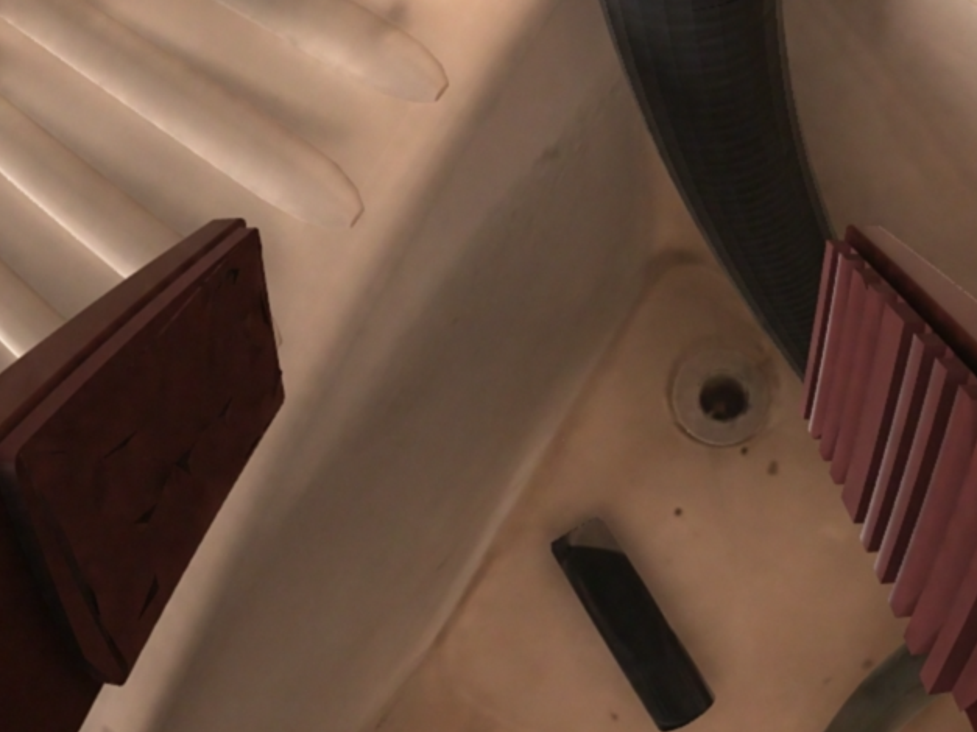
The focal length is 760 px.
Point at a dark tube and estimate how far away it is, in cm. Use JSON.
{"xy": [620, 605], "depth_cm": 35.6}
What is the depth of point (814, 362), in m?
0.08
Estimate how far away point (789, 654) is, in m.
0.38
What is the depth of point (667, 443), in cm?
38.2
